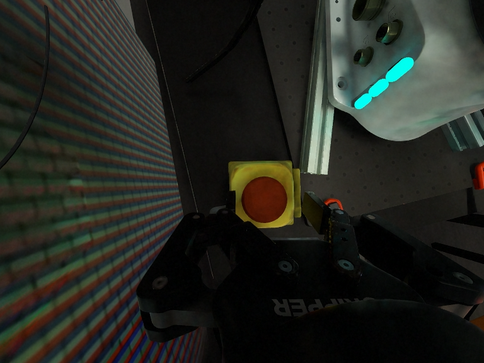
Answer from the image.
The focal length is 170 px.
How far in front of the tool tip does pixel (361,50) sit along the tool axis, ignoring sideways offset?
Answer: Still 2.2 inches.
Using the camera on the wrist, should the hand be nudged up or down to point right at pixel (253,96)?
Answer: Needs to go up.
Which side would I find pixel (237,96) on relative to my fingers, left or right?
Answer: Hmm, left.
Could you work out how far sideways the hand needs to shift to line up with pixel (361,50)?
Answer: Something like 3.9 inches right.
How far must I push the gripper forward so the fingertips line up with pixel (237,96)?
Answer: Pixel (237,96) is 5.2 inches ahead.
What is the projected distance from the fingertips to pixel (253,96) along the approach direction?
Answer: Still 5.3 inches.
